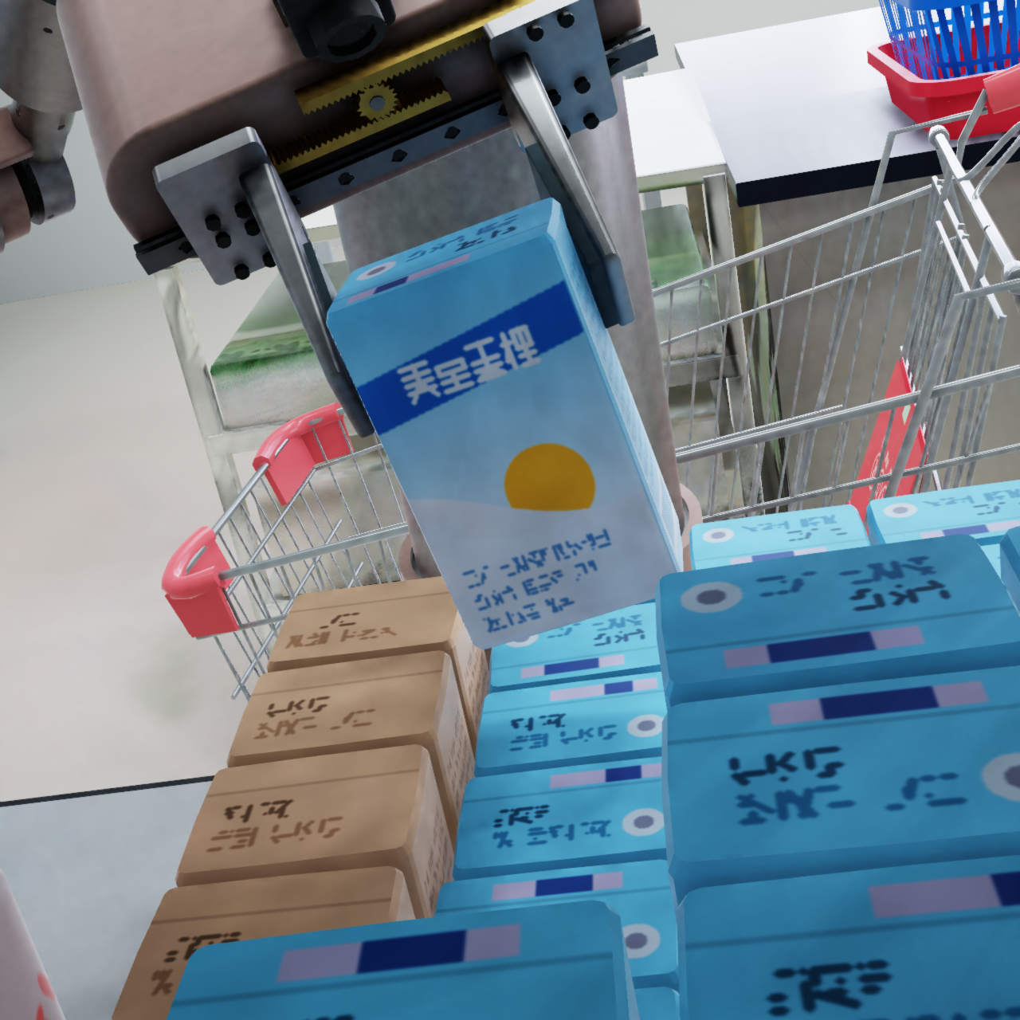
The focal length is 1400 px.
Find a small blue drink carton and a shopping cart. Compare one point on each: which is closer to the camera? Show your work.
Small blue drink carton: at (534, 418), depth ≈ 29.6 cm
Shopping cart: at (904, 412), depth ≈ 116.8 cm
Depths: 29.6 < 116.8
Closer: small blue drink carton
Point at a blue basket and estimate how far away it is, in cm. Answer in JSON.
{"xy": [1010, 10], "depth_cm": 132.0}
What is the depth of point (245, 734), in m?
0.33
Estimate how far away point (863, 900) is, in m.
0.15
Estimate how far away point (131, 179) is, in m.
0.35
